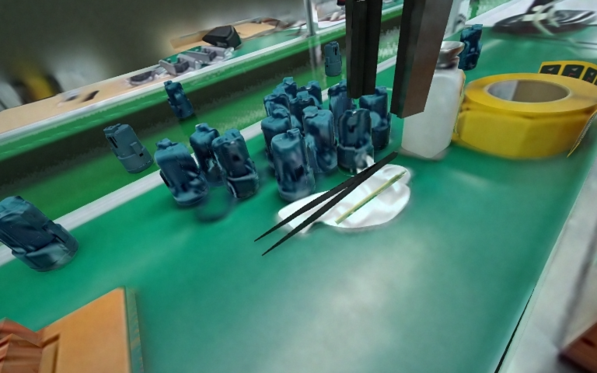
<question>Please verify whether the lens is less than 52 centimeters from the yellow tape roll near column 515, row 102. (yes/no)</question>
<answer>Yes.</answer>
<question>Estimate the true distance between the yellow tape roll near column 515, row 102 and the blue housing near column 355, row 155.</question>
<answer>Roughly 18.9 centimeters.</answer>
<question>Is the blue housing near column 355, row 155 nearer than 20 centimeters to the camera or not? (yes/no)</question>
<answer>No.</answer>
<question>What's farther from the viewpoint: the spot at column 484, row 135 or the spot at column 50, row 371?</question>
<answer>The spot at column 484, row 135.</answer>
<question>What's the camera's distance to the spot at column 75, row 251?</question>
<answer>Roughly 28.3 centimeters.</answer>
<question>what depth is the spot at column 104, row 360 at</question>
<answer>Roughly 17.4 centimeters.</answer>
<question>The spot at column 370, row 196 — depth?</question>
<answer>Roughly 25.1 centimeters.</answer>
